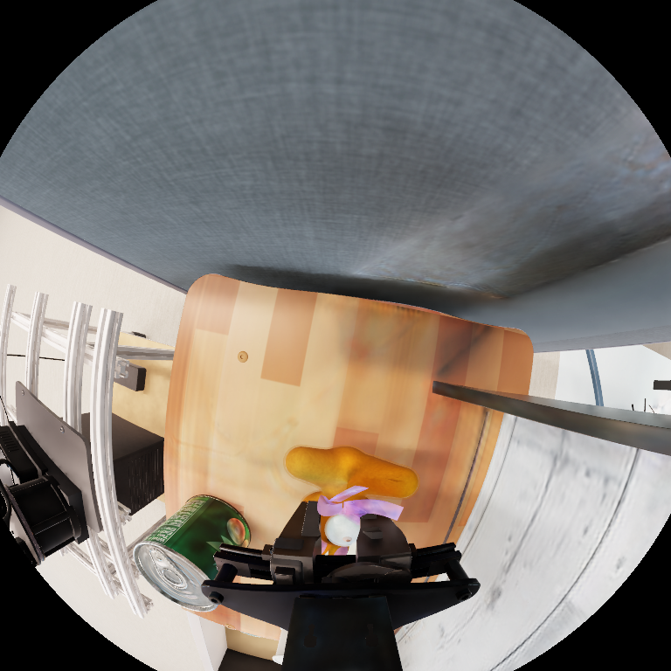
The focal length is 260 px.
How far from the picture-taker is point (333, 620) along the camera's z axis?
0.139ft

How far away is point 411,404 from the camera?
174 millimetres

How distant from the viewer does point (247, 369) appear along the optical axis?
17.8 centimetres

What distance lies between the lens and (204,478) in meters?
0.171

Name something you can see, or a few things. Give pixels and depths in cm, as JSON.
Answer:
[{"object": "orange plush bunny", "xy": [335, 473], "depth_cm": 10.5}, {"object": "green can", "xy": [207, 518], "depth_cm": 13.9}]

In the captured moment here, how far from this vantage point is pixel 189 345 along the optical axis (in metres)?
0.181

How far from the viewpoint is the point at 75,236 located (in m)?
0.121

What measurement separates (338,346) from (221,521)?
6.19 inches

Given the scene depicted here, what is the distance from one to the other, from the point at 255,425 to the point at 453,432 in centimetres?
14.5

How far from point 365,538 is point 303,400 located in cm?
10.6

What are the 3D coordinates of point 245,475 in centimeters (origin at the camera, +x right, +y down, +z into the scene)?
(-6.8, 10.6, 17.1)

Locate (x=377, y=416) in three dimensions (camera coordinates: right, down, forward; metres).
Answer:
(0.029, 0.056, 0.174)

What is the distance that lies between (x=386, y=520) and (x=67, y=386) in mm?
352

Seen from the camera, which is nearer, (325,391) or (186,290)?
(325,391)

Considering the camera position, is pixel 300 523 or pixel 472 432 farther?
pixel 472 432

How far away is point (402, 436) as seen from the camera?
0.172 m

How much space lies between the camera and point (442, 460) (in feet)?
0.557

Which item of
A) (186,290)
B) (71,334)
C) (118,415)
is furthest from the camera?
(118,415)
